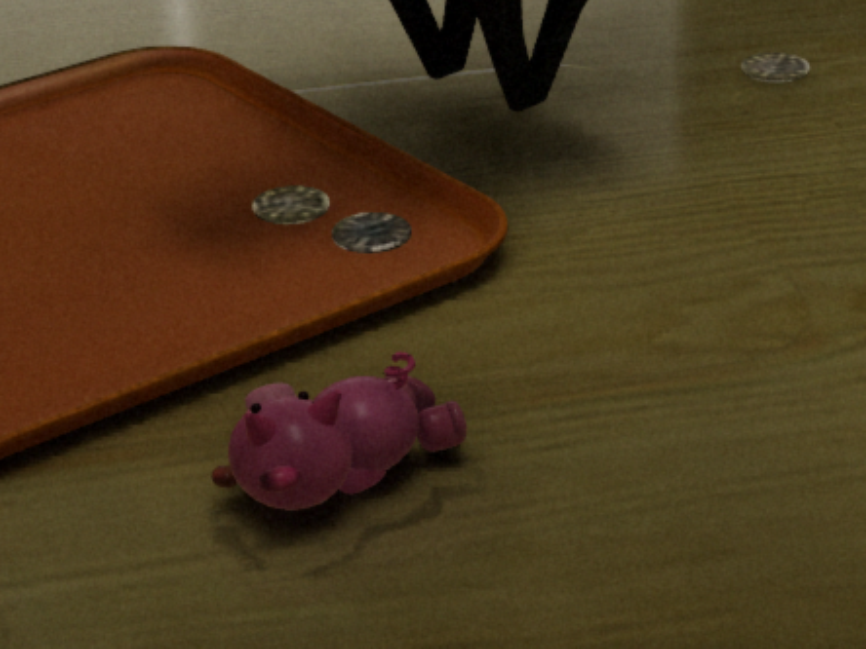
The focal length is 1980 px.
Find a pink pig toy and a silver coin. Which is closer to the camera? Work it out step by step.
Pink pig toy: pixel (389, 410), depth ≈ 49.9 cm
Silver coin: pixel (787, 65), depth ≈ 73.6 cm
Depths: 49.9 < 73.6
Closer: pink pig toy
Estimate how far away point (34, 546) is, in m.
0.49
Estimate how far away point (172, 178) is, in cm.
66.9
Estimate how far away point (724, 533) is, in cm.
48.4
